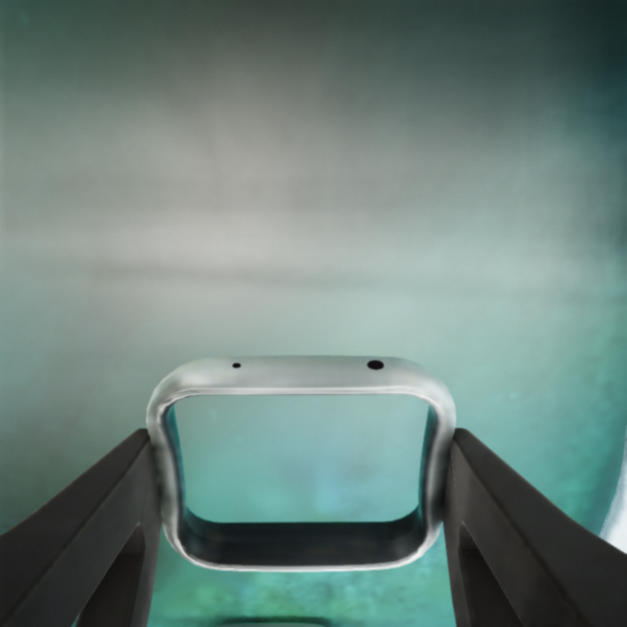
In three-dimensional space, how far apart are the point at <46, 220> and the point at <405, 469>? Answer: Approx. 0.106 meters
Work out whether the point at <335, 91> or the point at <467, 344> is the more distant one. Answer: The point at <467, 344>
Tell me the distance from the viewpoint to the point at <395, 412>. Answer: Approx. 0.179 meters
In this picture, how far from the camera is the point at <46, 220>? Answer: Approx. 0.154 meters
camera to the point at <69, 320> distance pls Answer: Approx. 0.166 meters
Estimate the camera's range to the point at <405, 469>. Answer: Approx. 0.189 meters
Tell me the distance from the camera to the point at <205, 349>. Answer: Approx. 0.170 meters
